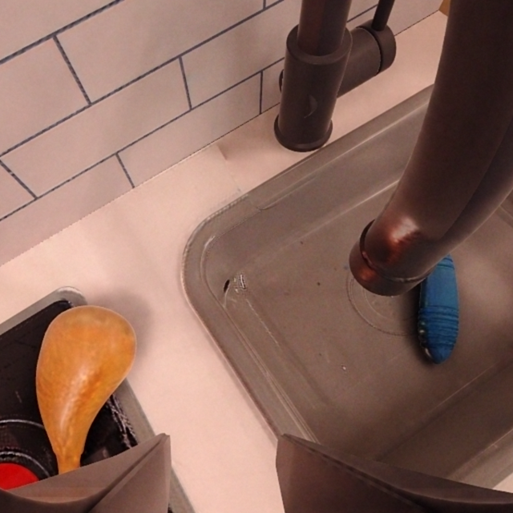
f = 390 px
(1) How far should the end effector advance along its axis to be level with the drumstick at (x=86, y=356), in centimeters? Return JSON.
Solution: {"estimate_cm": 6.6}
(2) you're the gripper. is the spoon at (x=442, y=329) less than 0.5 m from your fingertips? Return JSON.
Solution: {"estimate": true}
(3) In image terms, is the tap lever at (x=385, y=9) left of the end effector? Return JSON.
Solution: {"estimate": false}
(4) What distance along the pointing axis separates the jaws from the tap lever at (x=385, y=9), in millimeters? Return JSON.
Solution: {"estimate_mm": 154}
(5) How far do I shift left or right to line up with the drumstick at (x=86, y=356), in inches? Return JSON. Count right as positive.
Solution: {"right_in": -2.3}
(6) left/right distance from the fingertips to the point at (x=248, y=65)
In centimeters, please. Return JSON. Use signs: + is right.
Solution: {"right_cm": 2.1}
